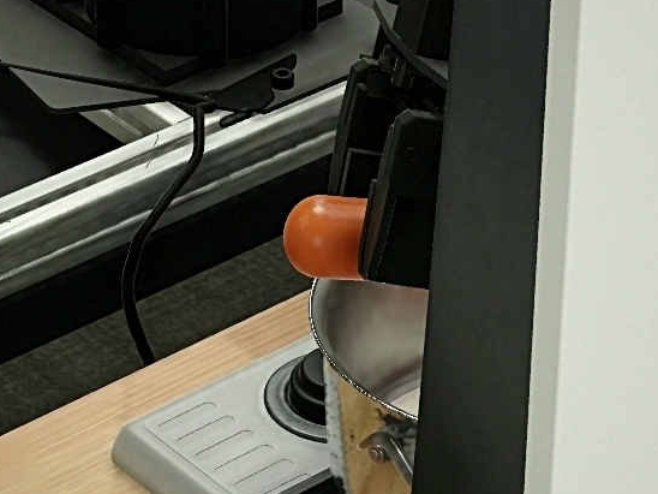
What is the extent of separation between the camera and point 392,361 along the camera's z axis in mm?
972

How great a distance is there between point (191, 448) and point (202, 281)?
3.808 ft

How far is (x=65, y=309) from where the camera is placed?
1.14 metres

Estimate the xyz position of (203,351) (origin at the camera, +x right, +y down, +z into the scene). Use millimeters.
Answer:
(-43, 36, 1052)

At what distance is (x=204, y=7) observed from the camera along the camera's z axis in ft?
3.89

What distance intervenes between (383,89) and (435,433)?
0.12 m

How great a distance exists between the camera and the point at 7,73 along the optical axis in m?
1.21

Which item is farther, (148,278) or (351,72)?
(148,278)

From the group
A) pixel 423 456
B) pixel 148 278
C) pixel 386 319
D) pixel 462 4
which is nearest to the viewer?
pixel 462 4

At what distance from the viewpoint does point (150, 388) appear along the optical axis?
1.03 metres

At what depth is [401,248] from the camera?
33.64 inches

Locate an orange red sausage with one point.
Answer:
[325,238]

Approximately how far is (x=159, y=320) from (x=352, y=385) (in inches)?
48.68

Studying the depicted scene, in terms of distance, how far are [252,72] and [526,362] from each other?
0.46 meters

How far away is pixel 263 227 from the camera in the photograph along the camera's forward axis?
119.7 cm

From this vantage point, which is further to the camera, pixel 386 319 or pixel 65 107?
pixel 65 107

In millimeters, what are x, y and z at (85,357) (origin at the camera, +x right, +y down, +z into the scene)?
(-164, 74, 2069)

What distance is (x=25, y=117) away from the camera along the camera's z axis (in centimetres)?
122.9
